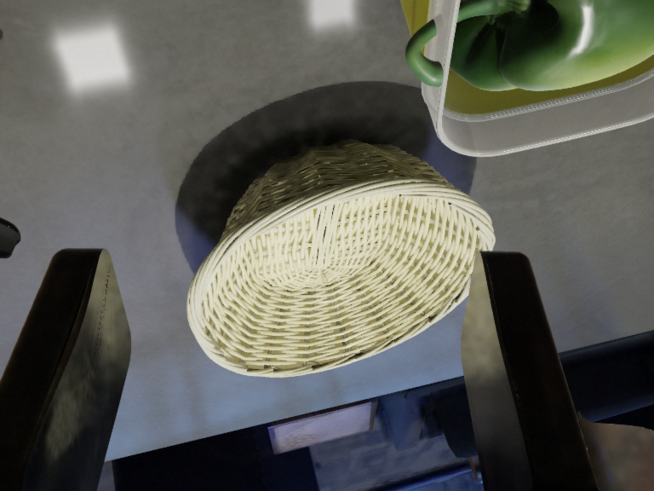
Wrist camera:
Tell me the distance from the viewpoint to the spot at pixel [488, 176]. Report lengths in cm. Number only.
43.2
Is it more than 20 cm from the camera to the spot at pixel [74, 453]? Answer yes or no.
no
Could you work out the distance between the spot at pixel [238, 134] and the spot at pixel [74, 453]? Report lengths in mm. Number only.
261
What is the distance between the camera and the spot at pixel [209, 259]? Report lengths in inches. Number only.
12.7
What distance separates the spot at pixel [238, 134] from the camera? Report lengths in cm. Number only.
33.7
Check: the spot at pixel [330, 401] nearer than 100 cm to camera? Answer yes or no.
yes
